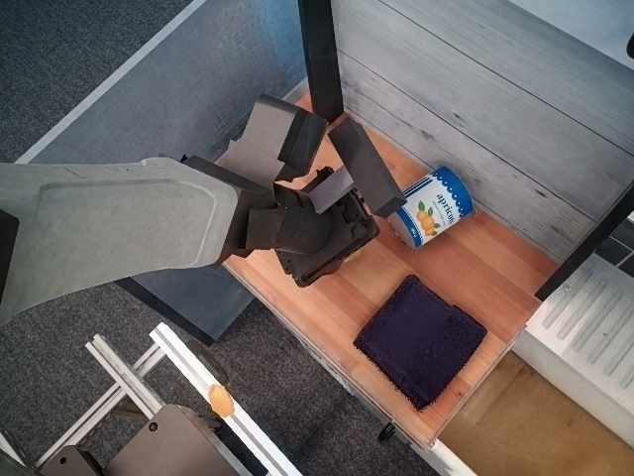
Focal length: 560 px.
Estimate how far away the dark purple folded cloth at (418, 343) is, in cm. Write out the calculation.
Actual size ≈ 10.3 cm
Edges: (378, 311), (456, 374)
Size in the image = √((456 - 378)² + (374 - 311)²) = 100 px
Distance = focal length × actual size / size in the image = 560 × 10.3 / 100 = 57.7 cm
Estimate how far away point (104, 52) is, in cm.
150.1
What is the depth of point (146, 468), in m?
0.539
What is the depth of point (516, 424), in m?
0.656
